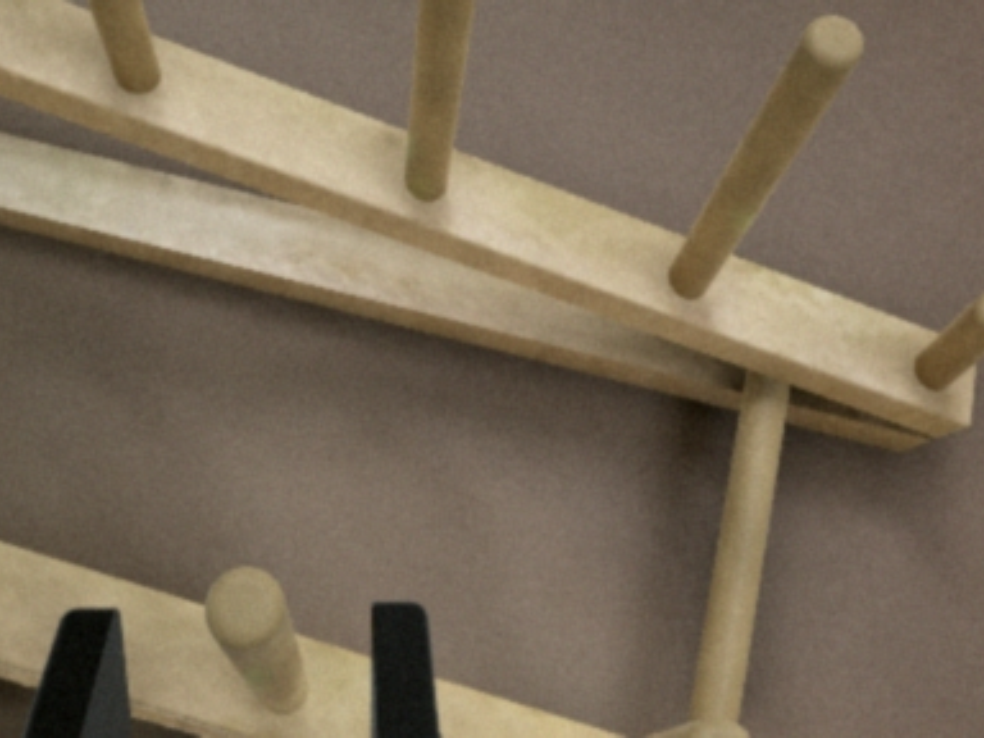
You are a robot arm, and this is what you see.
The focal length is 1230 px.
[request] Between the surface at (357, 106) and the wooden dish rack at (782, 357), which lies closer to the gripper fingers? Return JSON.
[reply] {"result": "wooden dish rack"}
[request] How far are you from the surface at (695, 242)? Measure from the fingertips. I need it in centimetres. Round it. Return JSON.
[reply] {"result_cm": 12}
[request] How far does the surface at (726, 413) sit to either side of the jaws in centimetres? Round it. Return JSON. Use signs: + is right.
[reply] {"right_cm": 10}
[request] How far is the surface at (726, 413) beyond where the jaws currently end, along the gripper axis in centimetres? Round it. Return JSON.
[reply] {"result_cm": 12}
